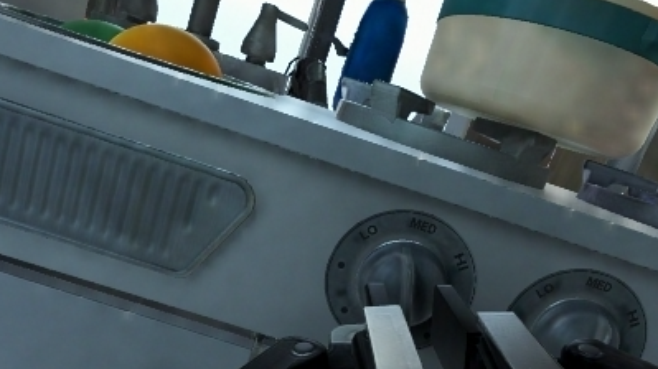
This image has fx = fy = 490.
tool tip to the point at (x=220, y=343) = 7.8 centimetres
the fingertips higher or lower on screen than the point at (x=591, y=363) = higher
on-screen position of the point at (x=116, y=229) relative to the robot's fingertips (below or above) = above
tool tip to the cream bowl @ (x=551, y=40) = 13.1 centimetres
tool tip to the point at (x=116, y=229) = 11.3 centimetres
